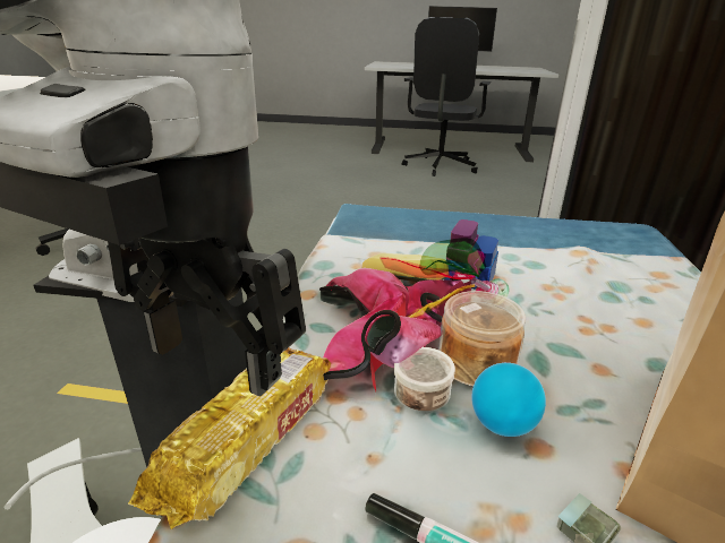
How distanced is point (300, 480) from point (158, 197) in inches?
10.25

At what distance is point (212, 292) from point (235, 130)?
96 mm

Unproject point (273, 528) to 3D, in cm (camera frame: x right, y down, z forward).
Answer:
(-6.4, 18.5, 33.8)

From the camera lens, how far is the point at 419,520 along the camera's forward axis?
1.064ft

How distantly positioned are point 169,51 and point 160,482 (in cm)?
28.2

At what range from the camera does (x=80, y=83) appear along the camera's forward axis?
0.216 meters

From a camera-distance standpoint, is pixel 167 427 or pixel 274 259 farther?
pixel 167 427

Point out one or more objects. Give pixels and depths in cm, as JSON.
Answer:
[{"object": "gold snack pack", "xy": [227, 432], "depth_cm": 35.3}, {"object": "colourful toy", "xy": [442, 259], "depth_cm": 51.1}, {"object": "blue ball", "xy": [505, 387], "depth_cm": 38.4}]

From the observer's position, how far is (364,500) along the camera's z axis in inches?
14.06

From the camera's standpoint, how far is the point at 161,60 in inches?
8.37

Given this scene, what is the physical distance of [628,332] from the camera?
558mm

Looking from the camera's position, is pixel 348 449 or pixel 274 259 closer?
pixel 274 259

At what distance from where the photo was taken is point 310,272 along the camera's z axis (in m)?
0.687

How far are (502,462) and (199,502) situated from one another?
0.237 metres

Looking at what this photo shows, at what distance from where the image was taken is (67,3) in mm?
206

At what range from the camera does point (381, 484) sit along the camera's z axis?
1.213 feet

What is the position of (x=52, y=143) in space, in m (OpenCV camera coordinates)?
(-0.118, -0.049, 0.183)

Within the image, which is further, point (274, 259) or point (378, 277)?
point (378, 277)
